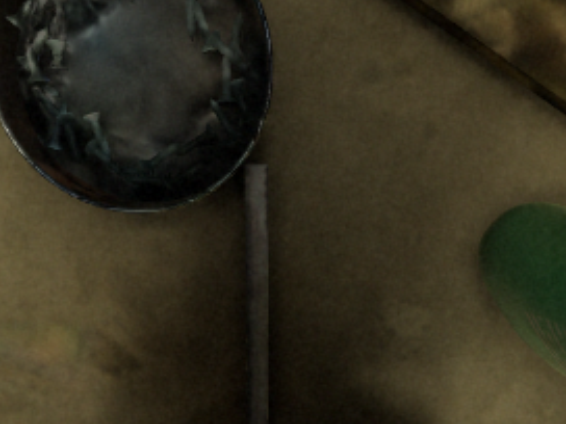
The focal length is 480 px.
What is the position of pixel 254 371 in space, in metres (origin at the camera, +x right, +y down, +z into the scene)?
(-0.012, 0.067, 0.190)

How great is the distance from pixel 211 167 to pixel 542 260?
0.113 meters

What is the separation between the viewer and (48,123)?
0.546ft

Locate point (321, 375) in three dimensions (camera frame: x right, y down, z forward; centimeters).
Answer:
(1.6, 7.1, 19.8)

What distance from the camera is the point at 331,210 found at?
0.190m

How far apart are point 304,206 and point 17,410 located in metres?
0.153

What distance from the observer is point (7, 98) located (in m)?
0.156

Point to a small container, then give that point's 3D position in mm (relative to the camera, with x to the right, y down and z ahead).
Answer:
(125,84), at (-53, -40, 166)

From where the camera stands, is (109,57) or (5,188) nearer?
(109,57)

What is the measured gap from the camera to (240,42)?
16.5 cm

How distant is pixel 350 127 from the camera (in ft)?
0.610

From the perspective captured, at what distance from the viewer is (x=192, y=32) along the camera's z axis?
0.532 feet

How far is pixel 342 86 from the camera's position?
7.25 inches

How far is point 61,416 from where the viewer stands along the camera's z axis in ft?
0.647

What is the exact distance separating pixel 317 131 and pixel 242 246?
0.052 m

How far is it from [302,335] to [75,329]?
9.5cm
